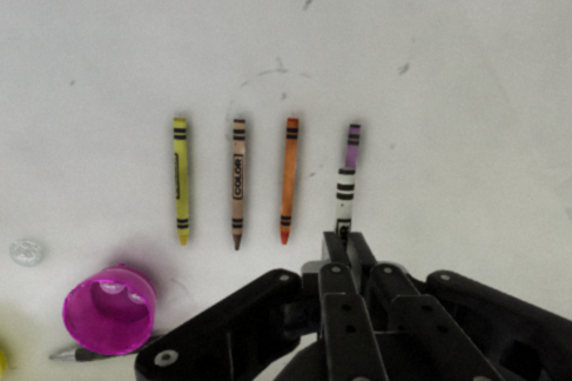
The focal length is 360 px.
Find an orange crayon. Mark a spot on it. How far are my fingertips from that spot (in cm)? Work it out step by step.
Where the fingertips would meet: at (339, 251), depth ≈ 17.4 cm
Orange crayon: at (291, 138), depth ≈ 23.2 cm
Ahead = object depth - fingertip depth = 23.2 - 17.4 = 5.8 cm
Right of the fingertips ≈ -2.4 cm
Down from the fingertips ≈ -6.9 cm
Distance = √(ahead² + right² + down²) = √(5.8² + (-2.4)² + (-6.9)²) = 9.3 cm
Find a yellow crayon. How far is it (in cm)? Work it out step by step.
Pixel: (184, 226)
Opposite edges: (179, 117), (184, 245)
Span in the image = √((184 - 179)² + (245 - 117)²) = 128 px
Real span ≈ 8.7 cm
Distance = focal length × real span / span in the image = 360 × 8.7 / 128 = 24.5 cm
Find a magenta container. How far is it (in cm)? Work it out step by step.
Pixel: (99, 320)
Opposite edges: (83, 281), (144, 342)
Span in the image = √((144 - 83)² + (342 - 281)²) = 86 px
Real span ≈ 5.8 cm
Distance = focal length × real span / span in the image = 360 × 5.8 / 86 = 24.3 cm
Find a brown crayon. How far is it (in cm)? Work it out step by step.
Pixel: (236, 208)
Opposite edges: (237, 250), (239, 118)
Span in the image = √((239 - 237)² + (250 - 118)²) = 132 px
Real span ≈ 9.1 cm
Distance = focal length × real span / span in the image = 360 × 9.1 / 132 = 24.8 cm
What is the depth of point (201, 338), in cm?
9.1
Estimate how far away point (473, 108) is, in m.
0.243
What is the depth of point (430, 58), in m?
0.230
